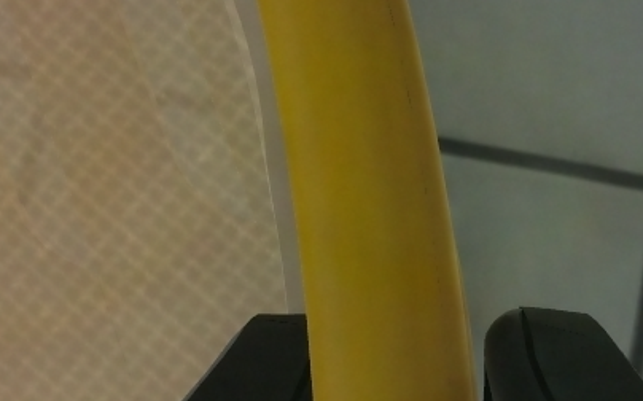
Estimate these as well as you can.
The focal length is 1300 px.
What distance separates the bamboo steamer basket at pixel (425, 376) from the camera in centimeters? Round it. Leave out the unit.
6
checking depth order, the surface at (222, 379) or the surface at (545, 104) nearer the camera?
surface at (222, 379)
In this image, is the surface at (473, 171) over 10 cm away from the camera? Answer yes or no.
Yes
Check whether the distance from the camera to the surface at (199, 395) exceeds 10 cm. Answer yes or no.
No
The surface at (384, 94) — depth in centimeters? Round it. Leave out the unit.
6
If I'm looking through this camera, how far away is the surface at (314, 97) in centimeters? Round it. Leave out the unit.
6
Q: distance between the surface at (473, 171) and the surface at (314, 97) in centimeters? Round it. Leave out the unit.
13
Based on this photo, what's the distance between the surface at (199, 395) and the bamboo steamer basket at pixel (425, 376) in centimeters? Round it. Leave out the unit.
1
